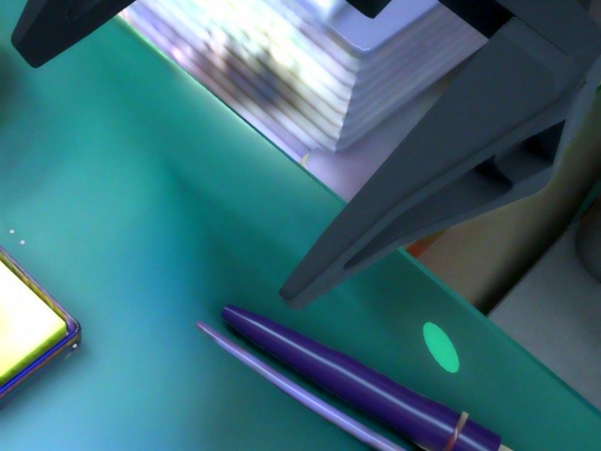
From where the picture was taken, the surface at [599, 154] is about 102.4 centimetres away.
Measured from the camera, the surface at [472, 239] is 81.6 centimetres away.
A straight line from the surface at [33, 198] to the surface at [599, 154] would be 70.2 centimetres long.
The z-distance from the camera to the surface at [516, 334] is 100.1 centimetres.
